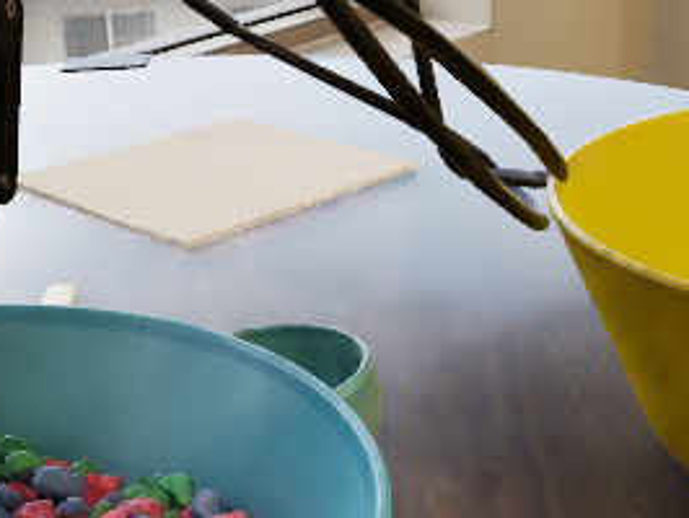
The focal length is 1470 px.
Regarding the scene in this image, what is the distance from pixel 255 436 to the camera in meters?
0.274

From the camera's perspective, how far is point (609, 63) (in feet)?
6.508

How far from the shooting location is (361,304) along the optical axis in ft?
1.566

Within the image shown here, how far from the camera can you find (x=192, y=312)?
476mm

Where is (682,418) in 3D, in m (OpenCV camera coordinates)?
(0.074, 0.036, 0.336)

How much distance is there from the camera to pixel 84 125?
71.0 centimetres

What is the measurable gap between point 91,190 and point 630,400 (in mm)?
268

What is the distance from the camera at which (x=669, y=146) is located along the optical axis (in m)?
0.418

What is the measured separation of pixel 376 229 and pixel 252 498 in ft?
0.925

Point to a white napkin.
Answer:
[242, 180]

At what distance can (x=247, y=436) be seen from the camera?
0.905ft

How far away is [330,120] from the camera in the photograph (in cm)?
69.5

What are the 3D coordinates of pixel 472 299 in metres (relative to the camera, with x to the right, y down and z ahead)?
(0.040, 0.013, 0.478)
